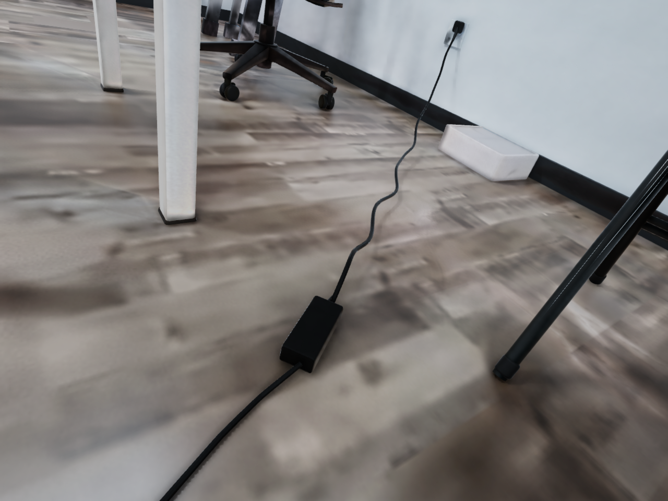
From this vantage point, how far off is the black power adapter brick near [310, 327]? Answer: It's 0.50 meters away.
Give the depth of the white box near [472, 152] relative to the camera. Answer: Maybe 1.27 meters.
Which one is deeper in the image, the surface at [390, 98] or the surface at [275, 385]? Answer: The surface at [390, 98] is more distant.
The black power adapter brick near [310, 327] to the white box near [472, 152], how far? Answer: Approximately 1.00 meters.
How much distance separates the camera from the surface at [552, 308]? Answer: Depth: 0.52 meters.
